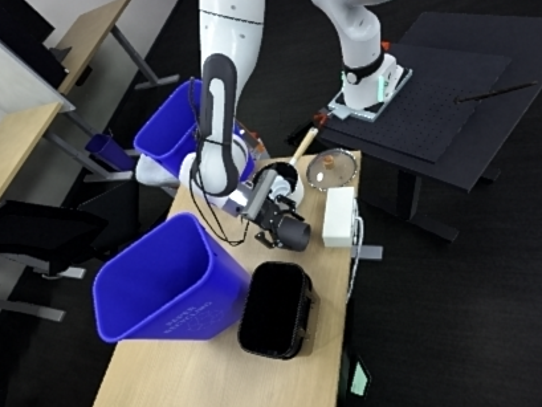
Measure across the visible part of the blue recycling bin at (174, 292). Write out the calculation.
Real size: about 30.8 cm
Opposite edges: (132, 244), (199, 340)
Size in the image = sqrt((199 - 132)^2 + (340 - 244)^2) = 117 px
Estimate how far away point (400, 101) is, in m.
0.92
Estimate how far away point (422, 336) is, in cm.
125.7
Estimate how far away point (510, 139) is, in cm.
150.2
